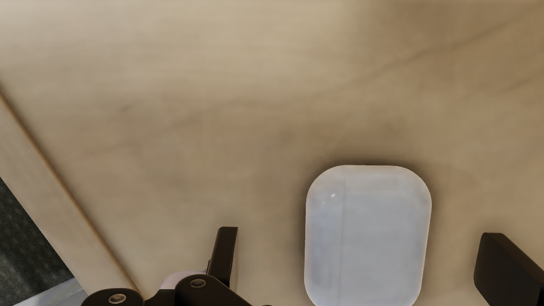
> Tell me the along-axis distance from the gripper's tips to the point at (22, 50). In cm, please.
0.7 centimetres.
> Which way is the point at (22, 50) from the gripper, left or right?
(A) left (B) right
A
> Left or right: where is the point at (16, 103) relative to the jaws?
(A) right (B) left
B
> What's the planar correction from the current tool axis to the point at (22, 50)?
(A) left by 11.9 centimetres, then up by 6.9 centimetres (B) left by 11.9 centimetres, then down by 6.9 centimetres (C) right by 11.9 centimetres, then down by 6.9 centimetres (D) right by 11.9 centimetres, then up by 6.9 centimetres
A
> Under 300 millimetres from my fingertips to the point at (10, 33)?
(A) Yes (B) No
A
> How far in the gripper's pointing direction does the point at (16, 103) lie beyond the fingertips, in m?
0.007 metres.
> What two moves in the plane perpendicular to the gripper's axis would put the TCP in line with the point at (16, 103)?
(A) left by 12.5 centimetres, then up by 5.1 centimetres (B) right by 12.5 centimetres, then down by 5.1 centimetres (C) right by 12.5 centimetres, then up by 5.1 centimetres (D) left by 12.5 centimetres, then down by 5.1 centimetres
A
